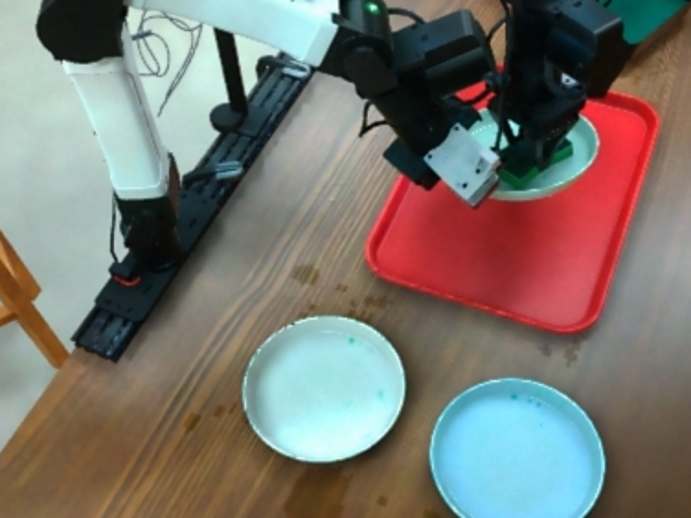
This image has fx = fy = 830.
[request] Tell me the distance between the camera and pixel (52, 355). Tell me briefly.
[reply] Estimated at 70.2 inches.
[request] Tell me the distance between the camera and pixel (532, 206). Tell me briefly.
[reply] Estimated at 42.8 inches.
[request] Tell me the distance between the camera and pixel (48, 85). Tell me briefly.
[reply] Estimated at 94.0 inches.
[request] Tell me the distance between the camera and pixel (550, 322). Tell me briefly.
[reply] Estimated at 38.7 inches.
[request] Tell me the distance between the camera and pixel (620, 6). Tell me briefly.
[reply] Estimated at 50.7 inches.
